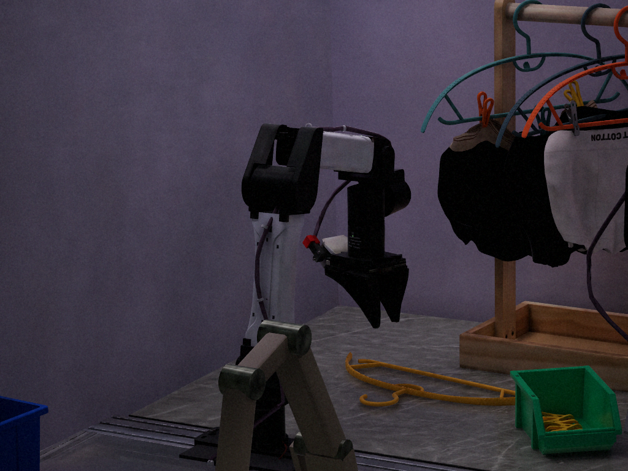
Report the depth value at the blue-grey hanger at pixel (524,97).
3.60 meters
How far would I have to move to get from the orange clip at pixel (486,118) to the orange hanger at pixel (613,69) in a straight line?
0.22 meters
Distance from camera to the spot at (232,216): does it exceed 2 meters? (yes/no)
yes
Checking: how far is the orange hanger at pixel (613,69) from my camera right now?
3.60 meters
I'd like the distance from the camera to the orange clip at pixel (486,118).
3.69 meters
